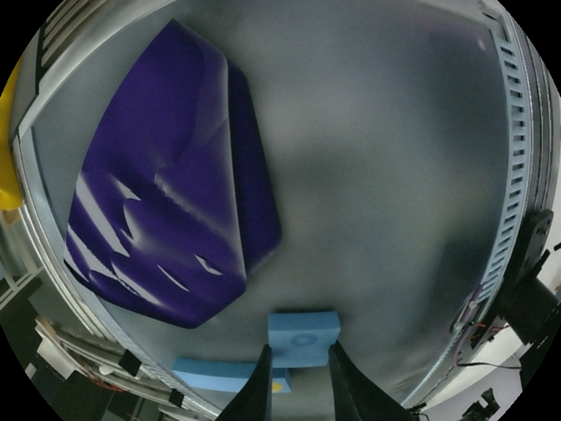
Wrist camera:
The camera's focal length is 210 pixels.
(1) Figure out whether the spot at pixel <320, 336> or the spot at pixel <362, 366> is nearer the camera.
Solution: spot at pixel <320, 336>
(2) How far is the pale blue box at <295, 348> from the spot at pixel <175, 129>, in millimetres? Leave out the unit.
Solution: 136
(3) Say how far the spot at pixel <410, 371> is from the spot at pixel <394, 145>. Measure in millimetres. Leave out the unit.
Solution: 285
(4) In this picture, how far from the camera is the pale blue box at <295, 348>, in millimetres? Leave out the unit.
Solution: 111
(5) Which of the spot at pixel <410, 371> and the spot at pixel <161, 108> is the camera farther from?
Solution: spot at pixel <410, 371>
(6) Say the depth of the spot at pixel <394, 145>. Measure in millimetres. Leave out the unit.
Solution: 82
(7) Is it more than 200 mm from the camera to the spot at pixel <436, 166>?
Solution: no
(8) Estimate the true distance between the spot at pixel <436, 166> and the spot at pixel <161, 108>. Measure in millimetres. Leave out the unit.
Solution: 132
